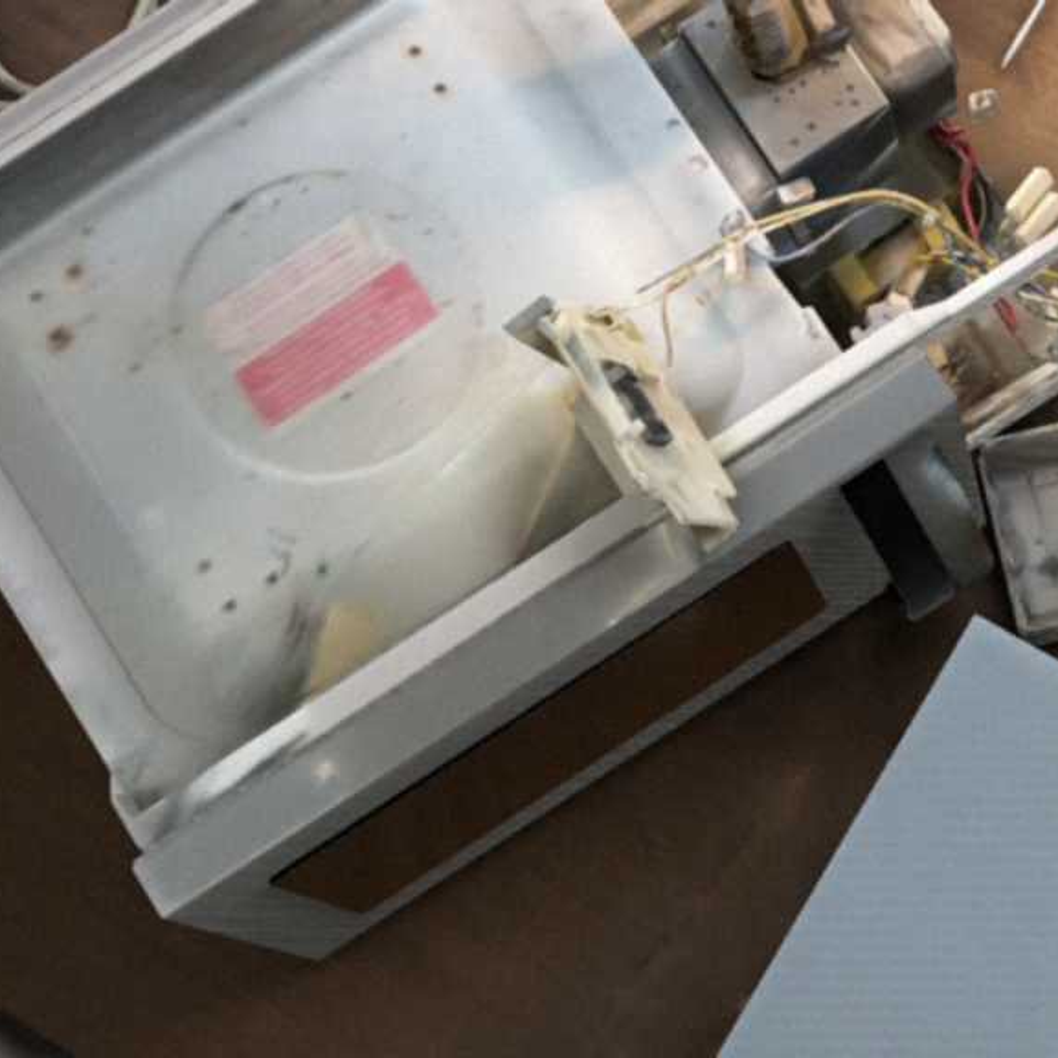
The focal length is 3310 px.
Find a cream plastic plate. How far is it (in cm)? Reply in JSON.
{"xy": [610, 357], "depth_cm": 139.2}
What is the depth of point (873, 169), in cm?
156.7
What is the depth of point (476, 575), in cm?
145.4
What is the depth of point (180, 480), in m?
1.454
